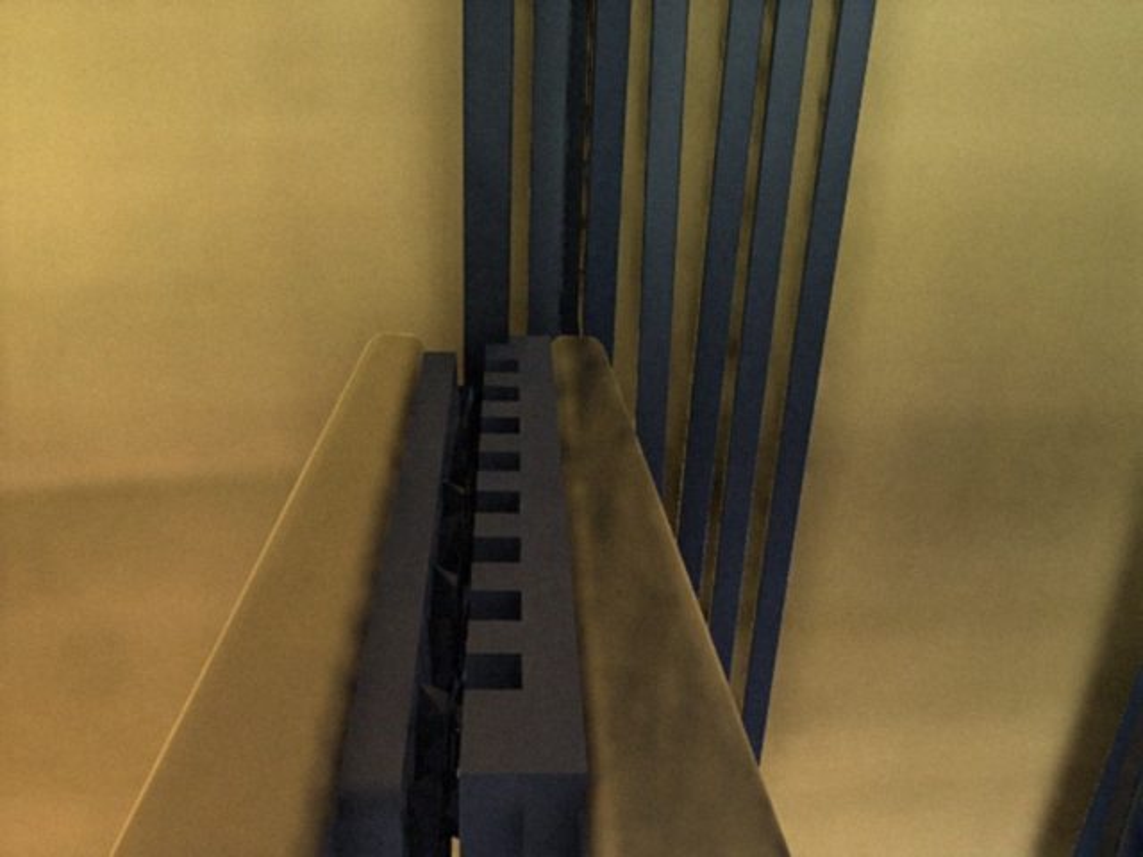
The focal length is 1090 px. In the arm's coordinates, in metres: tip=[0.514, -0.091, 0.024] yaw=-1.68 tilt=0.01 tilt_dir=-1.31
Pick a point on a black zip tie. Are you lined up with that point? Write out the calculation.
Black zip tie: pixel (611, 86)
Spot straight below the gripper: (489, 351)
Offset right in the picture ≈ 0.010 m
Offset up in the picture ≈ 0.023 m
Picture right, in the arm's axes = (cos(yaw), sin(yaw)) = (cos(-1.68), sin(-1.68)) = (-0.109, -0.994)
Picture up, in the arm's axes = (-sin(yaw), cos(yaw)) = (0.994, -0.109)
Move = offset right × picture right + offset up × picture up = 0.010 × (-0.109, -0.994) + 0.023 × (0.994, -0.109) = (0.022, -0.012) m
Goal = tip + move = (0.514, -0.091) + (0.022, -0.012) = (0.536, -0.103) m
Distance to move = √(0.022² + (-0.012)²) = 0.025 m
Lined up (within 0.02 m)? 0.025 ≥ 0.02, so no
